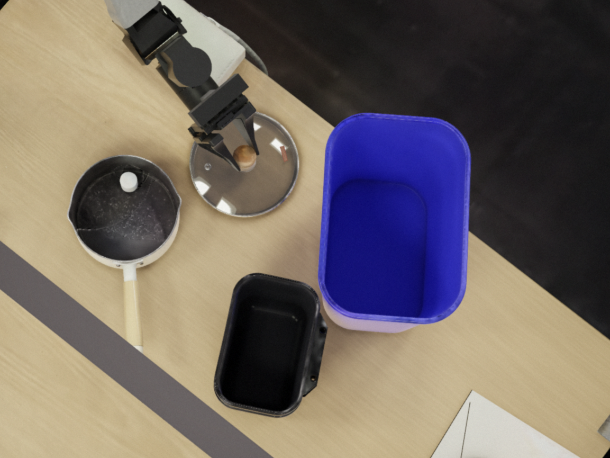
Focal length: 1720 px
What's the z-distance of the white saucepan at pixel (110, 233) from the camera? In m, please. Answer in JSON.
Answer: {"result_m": 2.64}
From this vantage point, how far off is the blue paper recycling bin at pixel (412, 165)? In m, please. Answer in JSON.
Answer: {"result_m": 2.58}
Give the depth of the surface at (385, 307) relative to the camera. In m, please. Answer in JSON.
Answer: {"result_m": 2.64}
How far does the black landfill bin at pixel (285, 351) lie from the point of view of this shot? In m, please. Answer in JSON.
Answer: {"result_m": 2.57}
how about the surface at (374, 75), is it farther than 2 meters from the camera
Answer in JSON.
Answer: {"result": true}
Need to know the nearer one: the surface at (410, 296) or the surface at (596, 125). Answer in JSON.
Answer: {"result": "surface at (410, 296)"}
